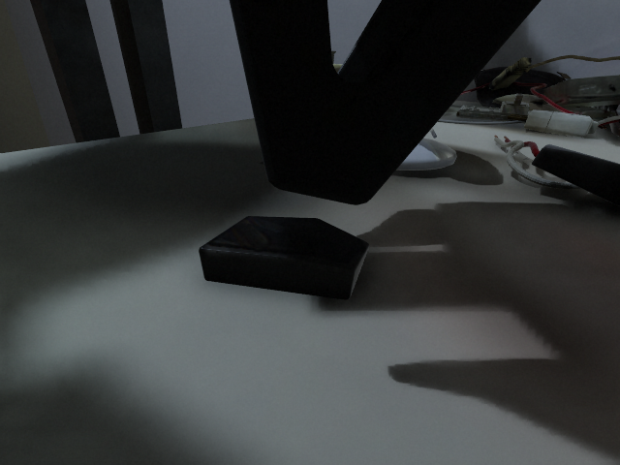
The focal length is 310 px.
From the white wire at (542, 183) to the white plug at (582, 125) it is 19.7cm.
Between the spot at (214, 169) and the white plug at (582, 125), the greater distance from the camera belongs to the white plug at (582, 125).
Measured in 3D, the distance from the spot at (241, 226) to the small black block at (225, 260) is 1.3cm.
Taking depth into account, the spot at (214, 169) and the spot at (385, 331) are 13.5cm apart.
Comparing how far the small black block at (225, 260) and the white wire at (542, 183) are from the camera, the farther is the white wire.
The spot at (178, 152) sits 19.8cm from the camera.
